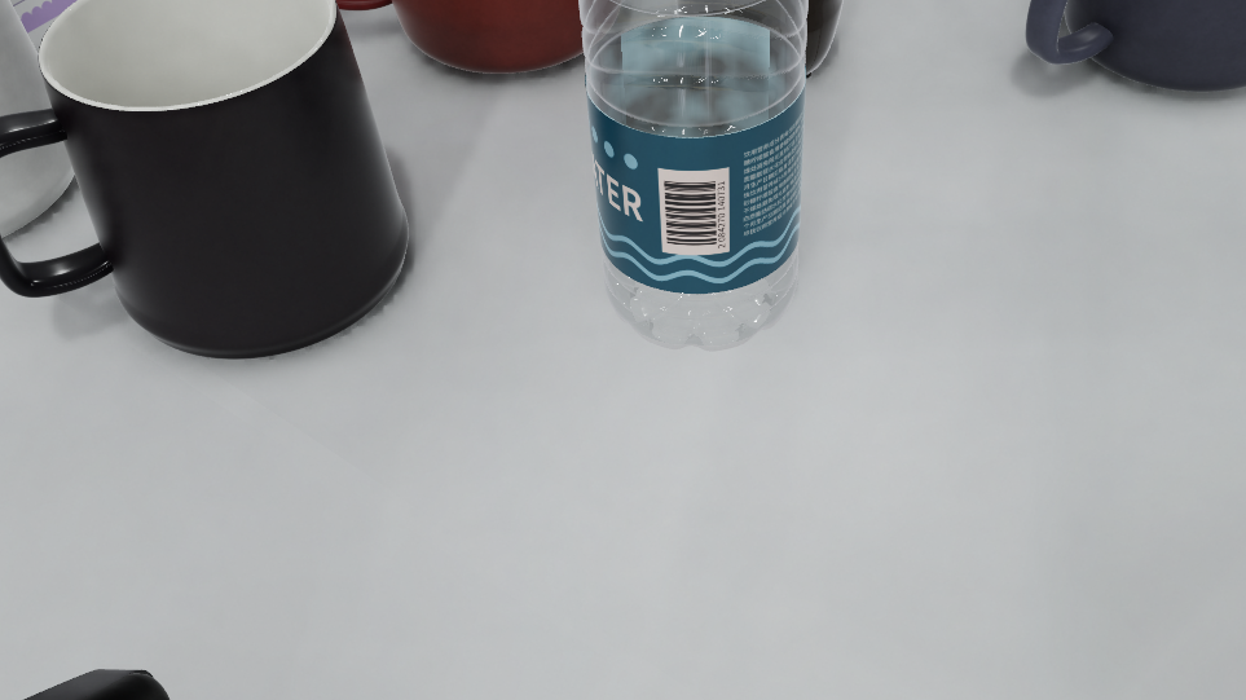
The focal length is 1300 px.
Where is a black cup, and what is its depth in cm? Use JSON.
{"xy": [232, 144], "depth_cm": 34.8}
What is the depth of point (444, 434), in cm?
37.7
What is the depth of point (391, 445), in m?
0.38
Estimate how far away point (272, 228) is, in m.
0.37
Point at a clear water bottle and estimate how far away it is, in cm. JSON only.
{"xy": [732, 8], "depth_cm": 31.0}
